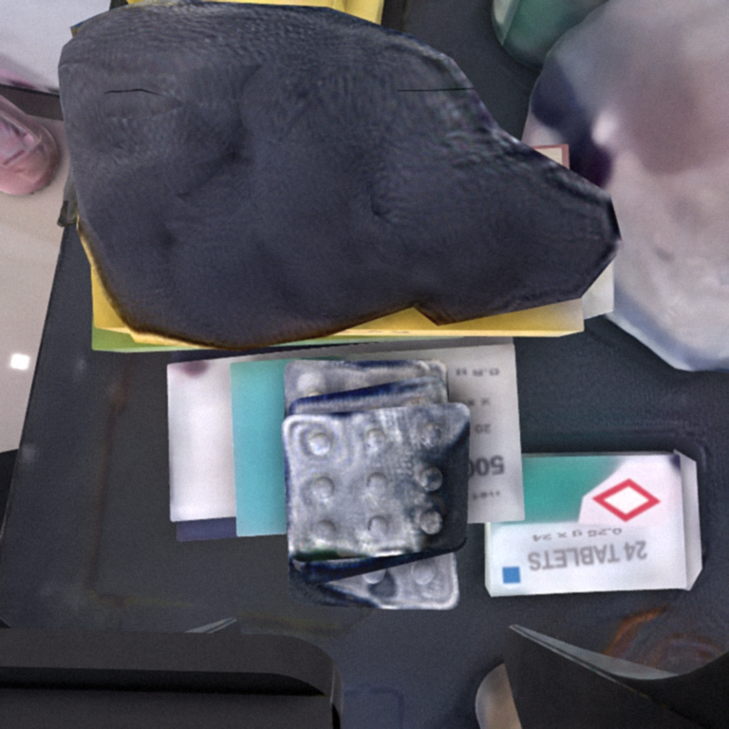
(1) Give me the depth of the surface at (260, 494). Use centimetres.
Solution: 20 centimeters from the camera.
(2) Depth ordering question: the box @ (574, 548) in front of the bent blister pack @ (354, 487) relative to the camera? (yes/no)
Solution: no
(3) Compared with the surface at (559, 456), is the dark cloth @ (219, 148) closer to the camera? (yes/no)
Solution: yes
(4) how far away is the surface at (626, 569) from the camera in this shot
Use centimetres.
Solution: Approximately 28 centimeters.
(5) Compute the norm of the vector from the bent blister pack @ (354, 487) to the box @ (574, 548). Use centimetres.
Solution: About 16 centimeters.
